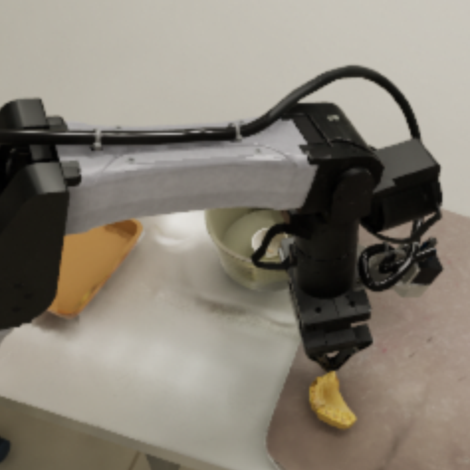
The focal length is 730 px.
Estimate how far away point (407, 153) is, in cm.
62.3
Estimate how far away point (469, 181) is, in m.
0.994
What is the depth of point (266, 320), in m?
0.844
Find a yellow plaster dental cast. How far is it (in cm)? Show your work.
Pixel: (330, 411)
Edge pixels: (317, 376), (340, 428)
Size in the image = sqrt((340 - 317)^2 + (428 - 376)^2) = 57 px
Real size: about 5.6 cm
Depth = focal length * real size / size in the image = 730 * 5.6 / 57 = 71.7 cm
